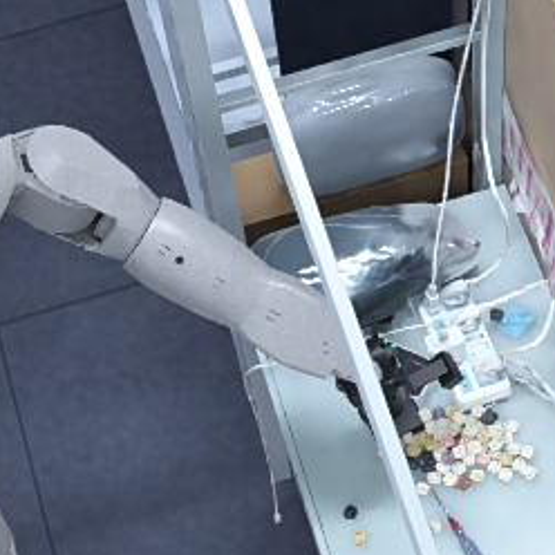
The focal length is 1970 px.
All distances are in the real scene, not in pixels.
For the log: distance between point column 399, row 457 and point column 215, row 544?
2.14 metres
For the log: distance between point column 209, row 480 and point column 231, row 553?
0.15 metres
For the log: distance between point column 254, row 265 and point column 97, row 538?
1.21 metres
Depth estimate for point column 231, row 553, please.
3.37 metres
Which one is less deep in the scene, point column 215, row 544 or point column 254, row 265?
point column 254, row 265
